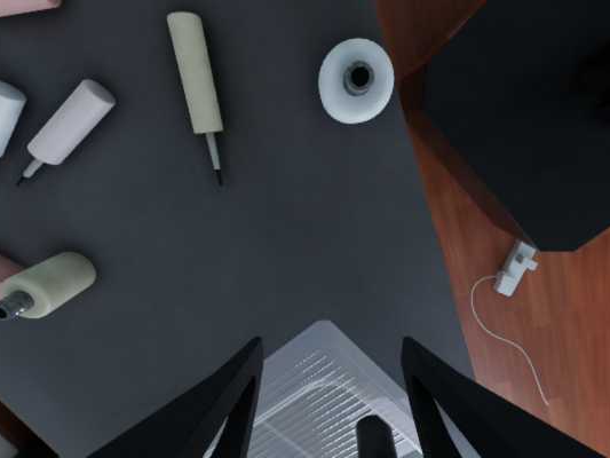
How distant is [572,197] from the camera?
2.049 ft

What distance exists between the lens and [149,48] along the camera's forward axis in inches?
6.25

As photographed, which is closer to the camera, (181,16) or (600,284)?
(181,16)

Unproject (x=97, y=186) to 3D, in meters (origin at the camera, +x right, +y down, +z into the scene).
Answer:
(-0.133, -0.028, 0.189)

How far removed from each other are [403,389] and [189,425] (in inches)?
8.67

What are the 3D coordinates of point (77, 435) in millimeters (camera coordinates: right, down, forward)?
(-214, 196, 278)

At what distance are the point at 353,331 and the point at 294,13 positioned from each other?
209 millimetres

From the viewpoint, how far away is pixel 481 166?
619 millimetres

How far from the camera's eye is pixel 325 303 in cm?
20.7

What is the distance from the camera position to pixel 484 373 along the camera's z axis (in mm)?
1135

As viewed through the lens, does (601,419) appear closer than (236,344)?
No

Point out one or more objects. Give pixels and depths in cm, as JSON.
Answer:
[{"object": "cream bottle", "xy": [38, 298], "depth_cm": 17.6}, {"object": "cream brush cap", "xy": [192, 69], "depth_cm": 14.6}, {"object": "pale pink brush cap", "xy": [70, 129], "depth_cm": 16.3}, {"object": "white bottle", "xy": [353, 92], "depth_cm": 11.8}]

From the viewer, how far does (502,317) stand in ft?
3.397

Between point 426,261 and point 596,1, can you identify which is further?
point 596,1

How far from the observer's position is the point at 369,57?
121 millimetres

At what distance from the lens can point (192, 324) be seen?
0.731ft

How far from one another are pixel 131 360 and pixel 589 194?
924mm

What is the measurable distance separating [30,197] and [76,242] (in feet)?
0.124
